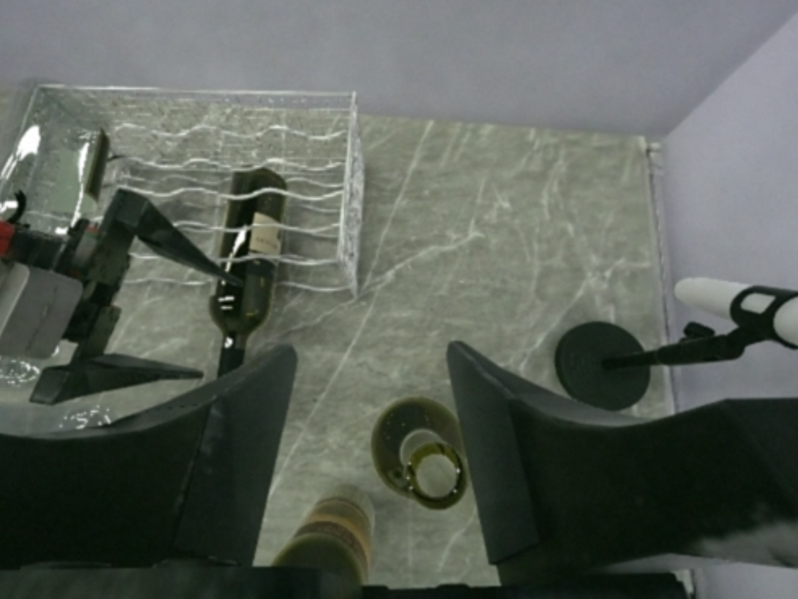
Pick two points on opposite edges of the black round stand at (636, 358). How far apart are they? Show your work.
Actual size ≈ 21.8 cm
Endpoints: (557, 376), (775, 329)
Size in pixels = √((775 - 557)² + (376 - 329)²) = 223 px
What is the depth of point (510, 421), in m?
0.081
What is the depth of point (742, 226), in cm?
42.3
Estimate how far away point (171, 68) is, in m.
0.544
